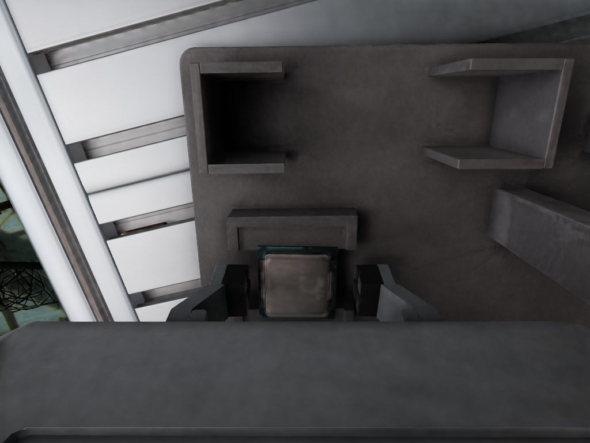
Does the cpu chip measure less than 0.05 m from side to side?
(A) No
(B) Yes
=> B
